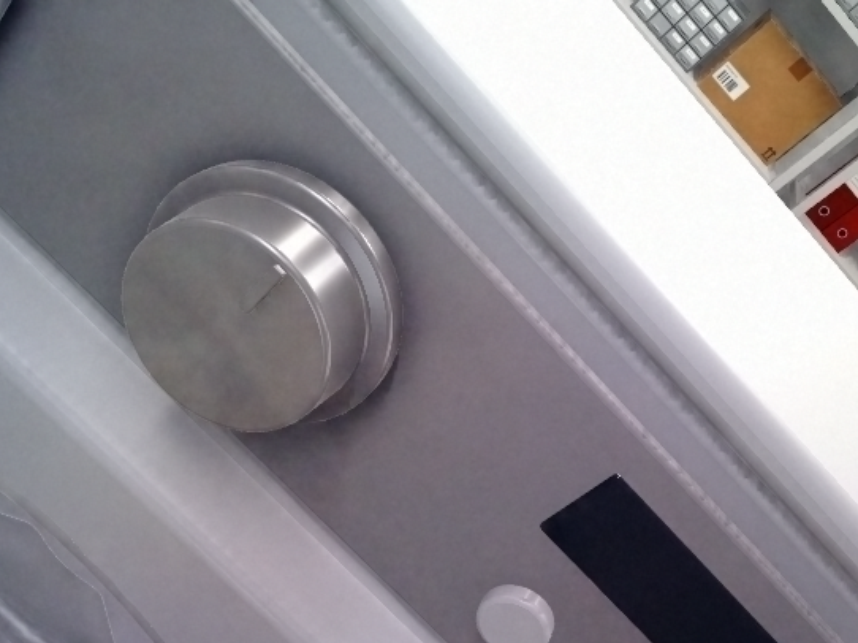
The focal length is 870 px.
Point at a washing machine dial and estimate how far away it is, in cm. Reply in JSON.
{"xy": [312, 320], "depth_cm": 13.6}
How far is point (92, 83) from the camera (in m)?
0.149
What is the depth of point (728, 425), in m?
0.147
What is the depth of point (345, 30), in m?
0.139
